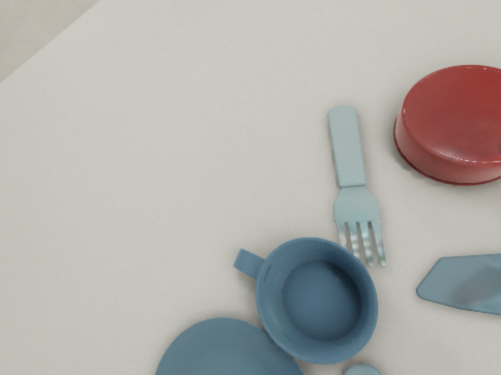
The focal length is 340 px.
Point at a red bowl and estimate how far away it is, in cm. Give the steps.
Position in the image: (470, 139)
Edges: (468, 65), (468, 185)
Size in pixels = 185 − 65 = 120 px
Actual size ≈ 7.1 cm
Depth = focal length × actual size / size in pixels = 340 × 7.1 / 120 = 20.1 cm
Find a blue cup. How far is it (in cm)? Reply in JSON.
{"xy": [304, 273], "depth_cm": 21.2}
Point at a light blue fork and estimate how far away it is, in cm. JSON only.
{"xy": [361, 210], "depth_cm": 21.4}
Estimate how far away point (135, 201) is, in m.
0.286
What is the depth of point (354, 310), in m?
0.194
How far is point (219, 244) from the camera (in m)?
0.243
